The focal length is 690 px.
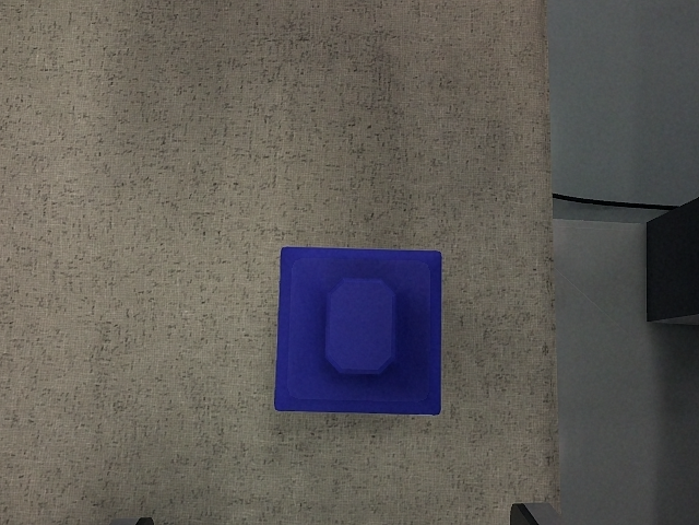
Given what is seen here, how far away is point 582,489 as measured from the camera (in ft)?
3.026

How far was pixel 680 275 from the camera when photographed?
2.830 ft

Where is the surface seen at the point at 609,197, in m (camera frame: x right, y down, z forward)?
(0.393, -0.098, 1.044)

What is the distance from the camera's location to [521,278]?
26.6 centimetres

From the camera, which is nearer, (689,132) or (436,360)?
(436,360)

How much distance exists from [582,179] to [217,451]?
2.982 ft

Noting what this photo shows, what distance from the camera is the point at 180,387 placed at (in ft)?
0.850

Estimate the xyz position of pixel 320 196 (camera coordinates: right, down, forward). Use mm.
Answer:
(-11, -26, 270)

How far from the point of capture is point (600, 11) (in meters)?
1.089

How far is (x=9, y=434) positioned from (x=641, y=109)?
3.399 feet

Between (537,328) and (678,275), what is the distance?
0.695 meters

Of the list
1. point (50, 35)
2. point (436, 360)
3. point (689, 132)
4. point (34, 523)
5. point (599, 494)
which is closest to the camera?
point (436, 360)

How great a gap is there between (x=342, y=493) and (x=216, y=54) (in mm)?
178

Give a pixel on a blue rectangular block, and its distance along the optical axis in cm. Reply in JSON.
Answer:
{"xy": [328, 310], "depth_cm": 16.9}

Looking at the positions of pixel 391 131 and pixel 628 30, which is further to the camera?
pixel 628 30

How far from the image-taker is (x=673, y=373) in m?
0.946

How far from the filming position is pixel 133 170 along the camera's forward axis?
272 millimetres

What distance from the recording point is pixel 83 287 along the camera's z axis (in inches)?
10.42
